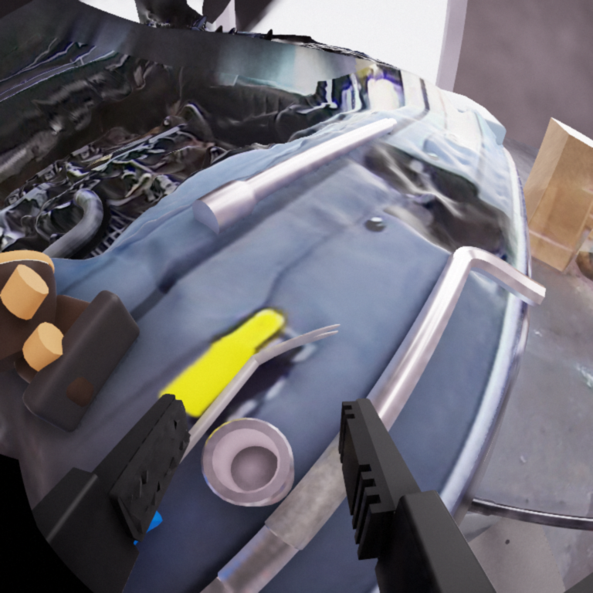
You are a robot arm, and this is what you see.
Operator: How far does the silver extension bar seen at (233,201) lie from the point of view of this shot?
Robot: 15.1 centimetres
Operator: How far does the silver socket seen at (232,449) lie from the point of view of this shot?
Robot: 8.3 centimetres
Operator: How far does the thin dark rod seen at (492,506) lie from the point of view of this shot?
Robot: 43.0 centimetres
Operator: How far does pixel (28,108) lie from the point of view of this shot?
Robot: 36.3 centimetres
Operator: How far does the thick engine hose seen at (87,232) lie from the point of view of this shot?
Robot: 29.1 centimetres
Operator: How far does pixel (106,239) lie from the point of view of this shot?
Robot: 31.9 centimetres
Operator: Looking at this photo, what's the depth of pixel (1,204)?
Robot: 39.3 centimetres
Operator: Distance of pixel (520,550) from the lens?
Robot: 36.1 centimetres
